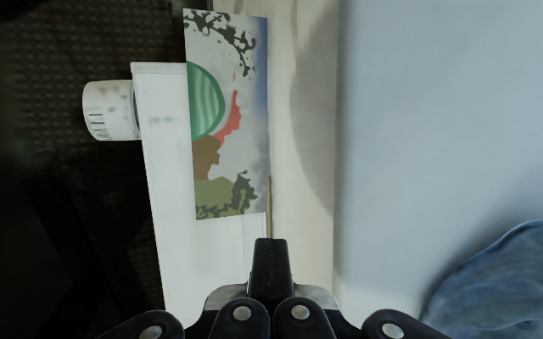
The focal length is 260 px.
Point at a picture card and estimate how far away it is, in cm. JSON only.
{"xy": [237, 154], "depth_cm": 26.2}
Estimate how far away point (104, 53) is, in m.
0.721
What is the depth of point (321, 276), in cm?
18.3
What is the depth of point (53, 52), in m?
0.688
